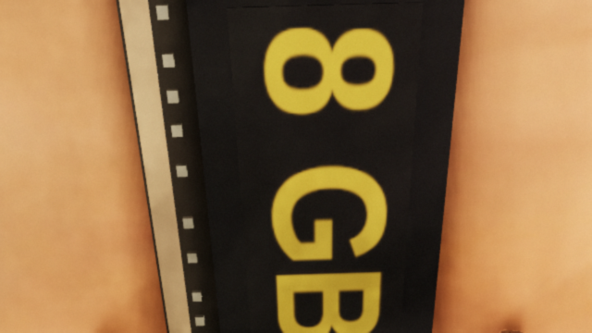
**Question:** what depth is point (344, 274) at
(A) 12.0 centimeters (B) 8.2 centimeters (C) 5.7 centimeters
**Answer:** (B)

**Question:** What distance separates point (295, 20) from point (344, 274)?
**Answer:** 3.1 centimeters

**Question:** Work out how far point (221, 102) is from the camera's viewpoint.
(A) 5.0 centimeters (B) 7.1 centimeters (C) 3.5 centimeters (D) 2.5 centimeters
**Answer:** (B)

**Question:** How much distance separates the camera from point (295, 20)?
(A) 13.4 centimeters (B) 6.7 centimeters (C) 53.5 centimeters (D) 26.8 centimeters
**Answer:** (B)

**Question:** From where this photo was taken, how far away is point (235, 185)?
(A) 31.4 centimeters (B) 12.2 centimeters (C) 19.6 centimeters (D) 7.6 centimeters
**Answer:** (D)

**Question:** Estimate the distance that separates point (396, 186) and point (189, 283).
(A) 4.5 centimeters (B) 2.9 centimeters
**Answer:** (B)

